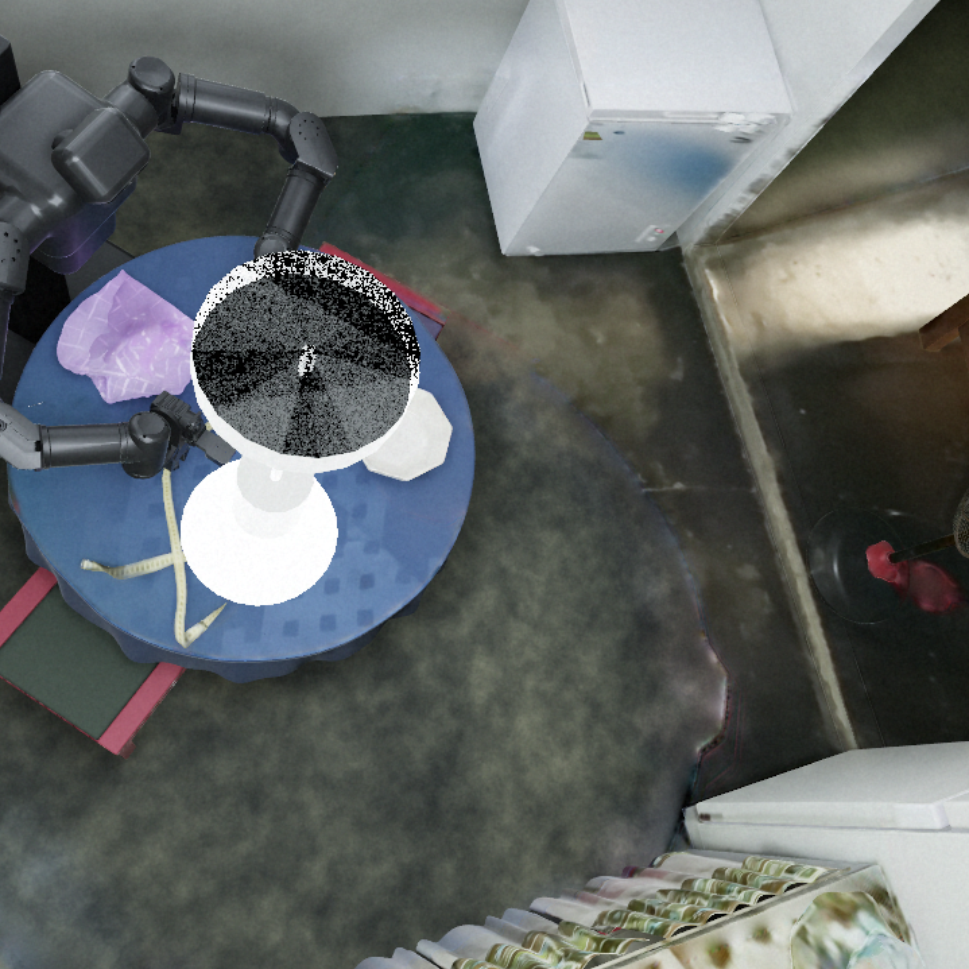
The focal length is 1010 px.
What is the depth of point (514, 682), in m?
3.05
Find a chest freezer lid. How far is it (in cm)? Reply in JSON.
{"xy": [658, 46], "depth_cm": 290.4}
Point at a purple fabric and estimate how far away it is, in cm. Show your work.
Pixel: (142, 359)
Edges: (77, 307), (184, 387)
Apparent size = √((184 − 77)² + (387 − 307)²) = 134 px
Physical size ≈ 28.3 cm
Depth = focal length × physical size / apparent size = 1010 × 28.3 / 134 = 213.3 cm
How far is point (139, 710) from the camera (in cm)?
228.8
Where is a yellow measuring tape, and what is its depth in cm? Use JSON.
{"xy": [148, 565], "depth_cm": 212.1}
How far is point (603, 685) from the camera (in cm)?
313.5
